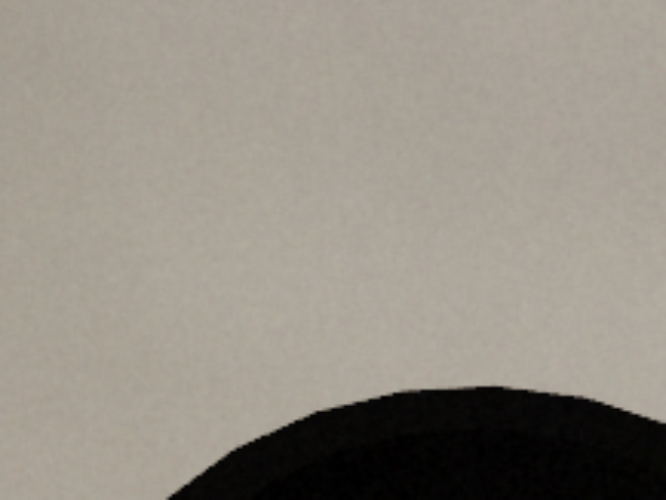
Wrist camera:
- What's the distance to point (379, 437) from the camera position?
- Approximately 0.080 m.
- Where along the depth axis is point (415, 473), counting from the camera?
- Approximately 0.081 m.
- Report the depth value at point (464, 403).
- Approximately 0.081 m.
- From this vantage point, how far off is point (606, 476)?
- Approximately 0.079 m.
